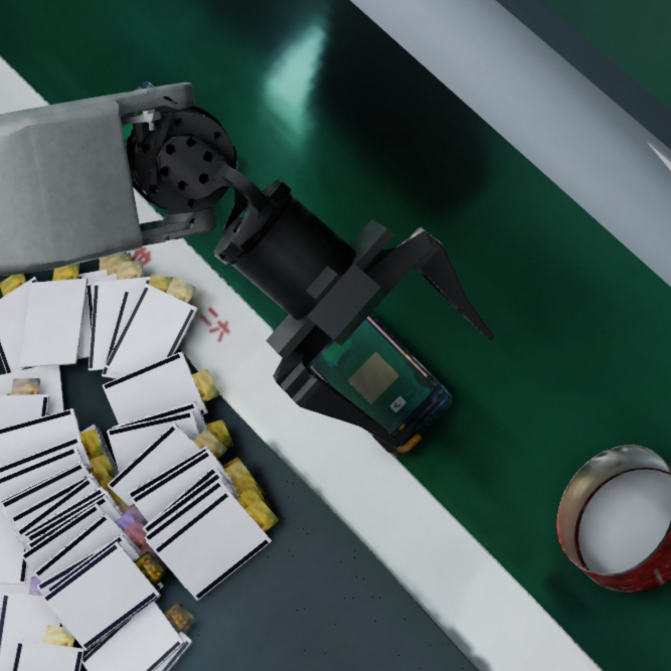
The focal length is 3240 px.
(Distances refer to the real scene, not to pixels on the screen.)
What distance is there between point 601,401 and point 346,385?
0.583 ft

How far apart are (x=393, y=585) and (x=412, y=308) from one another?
0.20m

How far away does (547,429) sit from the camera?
207.0 centimetres

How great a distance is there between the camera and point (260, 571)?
6.970 feet

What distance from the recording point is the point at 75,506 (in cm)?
215.6

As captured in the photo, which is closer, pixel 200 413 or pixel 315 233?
pixel 315 233

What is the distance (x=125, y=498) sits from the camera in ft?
7.07

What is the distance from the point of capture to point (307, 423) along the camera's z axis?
2.15 m

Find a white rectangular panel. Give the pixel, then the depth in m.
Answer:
[167, 666], 2.124 m

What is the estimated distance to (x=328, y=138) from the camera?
223.7 cm

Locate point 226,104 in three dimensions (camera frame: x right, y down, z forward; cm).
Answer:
(-7.7, -16.3, 228.8)

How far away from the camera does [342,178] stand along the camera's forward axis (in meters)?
2.22

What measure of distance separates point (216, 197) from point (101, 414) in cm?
30.7

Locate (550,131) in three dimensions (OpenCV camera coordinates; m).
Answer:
(0.098, -0.093, 1.476)

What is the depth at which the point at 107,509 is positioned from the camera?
2152mm

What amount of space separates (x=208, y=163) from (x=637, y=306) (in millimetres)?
306

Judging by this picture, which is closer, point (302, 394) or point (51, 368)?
point (302, 394)
